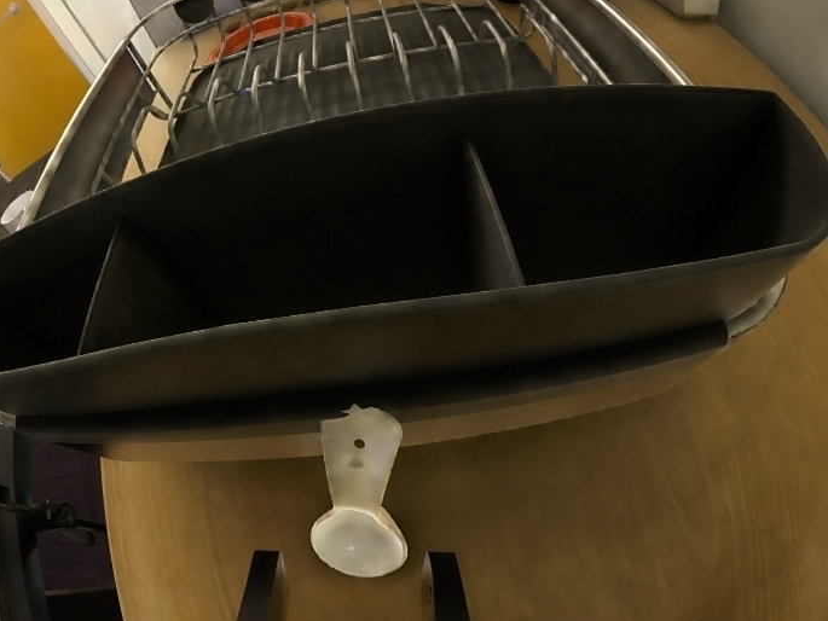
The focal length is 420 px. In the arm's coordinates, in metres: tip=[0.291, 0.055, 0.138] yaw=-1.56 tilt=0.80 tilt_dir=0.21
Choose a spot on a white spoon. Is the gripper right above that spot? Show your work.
White spoon: at (348, 532)
Going straight down, the gripper lands at: (396, 539)
Gap right in the picture ≈ -0.023 m
Gap up in the picture ≈ 0.002 m
Picture right, in the arm's axes = (cos(yaw), sin(yaw)) = (cos(-1.56), sin(-1.56)) = (0.011, -1.000)
Picture up, in the arm's axes = (-sin(yaw), cos(yaw)) = (1.000, 0.011)
Move = gap right × picture right + gap up × picture up = -0.023 × (0.011, -1.000) + 0.002 × (1.000, 0.011) = (0.002, 0.023) m
Target = tip + move = (0.291, 0.055) + (0.002, 0.023) = (0.293, 0.078) m
Distance to move = √(0.002² + 0.023²) = 0.023 m
Lined up (within 0.02 m)? 0.023 ≥ 0.02, so no
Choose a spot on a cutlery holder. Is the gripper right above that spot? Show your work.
Cutlery holder: at (673, 226)
Going straight down, the gripper lands at: (396, 539)
Gap right in the picture ≈ 0.113 m
Gap up in the picture ≈ 0.099 m
Picture right, in the arm's axes = (cos(yaw), sin(yaw)) = (cos(-1.56), sin(-1.56)) = (0.011, -1.000)
Picture up, in the arm's axes = (-sin(yaw), cos(yaw)) = (1.000, 0.011)
Move = gap right × picture right + gap up × picture up = 0.113 × (0.011, -1.000) + 0.099 × (1.000, 0.011) = (0.100, -0.112) m
Target = tip + move = (0.291, 0.055) + (0.100, -0.112) = (0.391, -0.057) m
Distance to move = √(0.100² + (-0.112)²) = 0.150 m
Lined up (within 0.02 m)? 0.150 ≥ 0.02, so no
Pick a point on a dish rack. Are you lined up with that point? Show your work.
Dish rack: at (73, 176)
Going straight down, the gripper lands at: (396, 539)
Gap right in the picture ≈ -0.182 m
Gap up in the picture ≈ 0.182 m
Picture right, in the arm's axes = (cos(yaw), sin(yaw)) = (cos(-1.56), sin(-1.56)) = (0.011, -1.000)
Picture up, in the arm's axes = (-sin(yaw), cos(yaw)) = (1.000, 0.011)
Move = gap right × picture right + gap up × picture up = -0.182 × (0.011, -1.000) + 0.182 × (1.000, 0.011) = (0.180, 0.184) m
Target = tip + move = (0.291, 0.055) + (0.180, 0.184) = (0.471, 0.239) m
Distance to move = √(0.180² + 0.184²) = 0.257 m
Lined up (within 0.02 m)? 0.257 ≥ 0.02, so no
